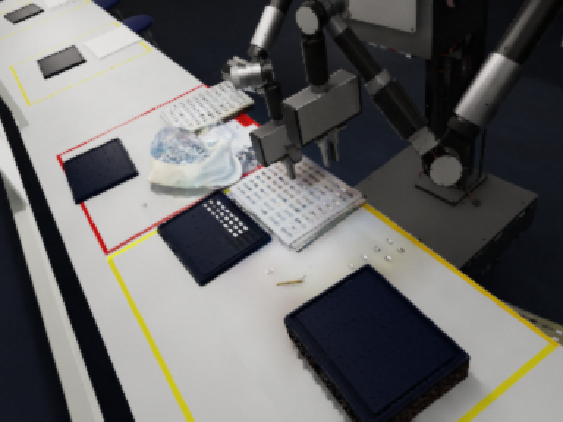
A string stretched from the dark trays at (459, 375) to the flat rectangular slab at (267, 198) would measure 61.3 centimetres.
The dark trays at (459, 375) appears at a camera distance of 78.4 centimetres.
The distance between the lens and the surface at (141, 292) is 108.9 centimetres.
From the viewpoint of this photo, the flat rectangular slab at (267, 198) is 120.8 centimetres away.
